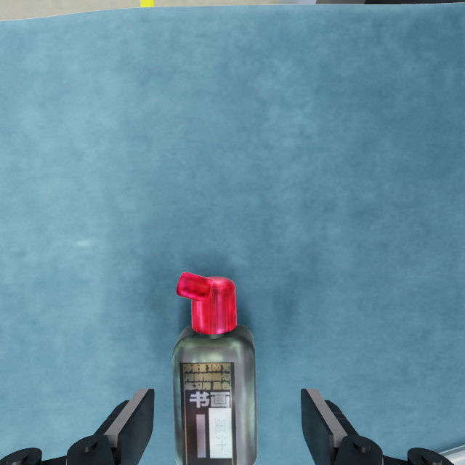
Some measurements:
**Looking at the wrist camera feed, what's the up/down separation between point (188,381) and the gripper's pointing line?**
up 0.007m

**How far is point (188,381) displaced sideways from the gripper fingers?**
left 0.022m

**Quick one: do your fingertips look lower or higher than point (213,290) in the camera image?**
lower

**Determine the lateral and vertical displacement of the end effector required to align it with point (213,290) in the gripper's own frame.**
left 0.008m, up 0.056m

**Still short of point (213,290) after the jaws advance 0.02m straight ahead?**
no

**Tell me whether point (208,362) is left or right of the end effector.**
left

